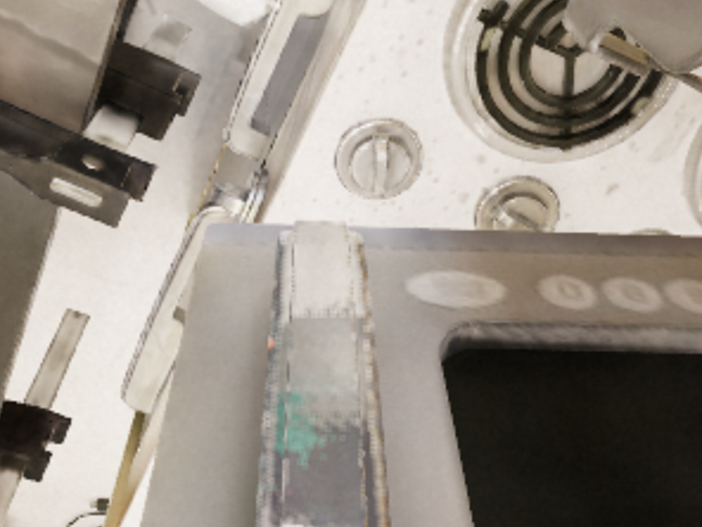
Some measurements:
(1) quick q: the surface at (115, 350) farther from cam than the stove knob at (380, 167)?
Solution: Yes
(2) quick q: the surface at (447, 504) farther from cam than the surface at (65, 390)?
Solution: No
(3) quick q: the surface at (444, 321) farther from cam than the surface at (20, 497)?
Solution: No
